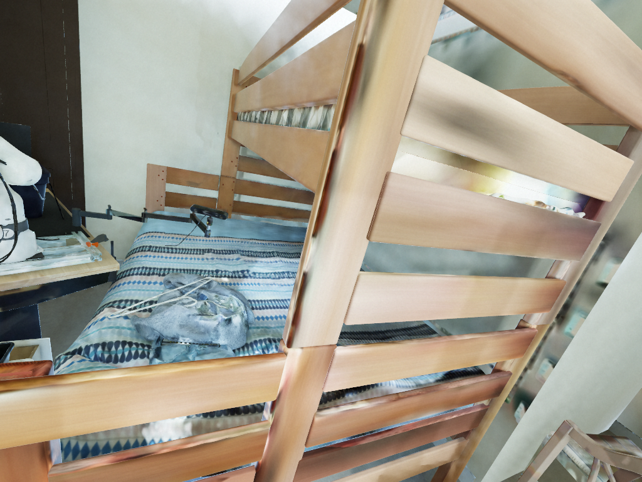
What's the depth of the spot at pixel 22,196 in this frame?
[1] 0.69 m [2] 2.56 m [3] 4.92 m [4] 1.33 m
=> [4] 1.33 m
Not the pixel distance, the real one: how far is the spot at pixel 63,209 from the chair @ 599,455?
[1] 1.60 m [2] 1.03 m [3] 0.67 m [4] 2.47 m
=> [4] 2.47 m
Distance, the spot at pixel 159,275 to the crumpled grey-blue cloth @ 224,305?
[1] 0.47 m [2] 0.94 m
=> [1] 0.47 m
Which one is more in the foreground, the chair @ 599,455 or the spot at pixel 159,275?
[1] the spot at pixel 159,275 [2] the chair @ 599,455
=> [2] the chair @ 599,455
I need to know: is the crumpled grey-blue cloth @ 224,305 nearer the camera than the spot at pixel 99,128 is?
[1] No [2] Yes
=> [2] Yes
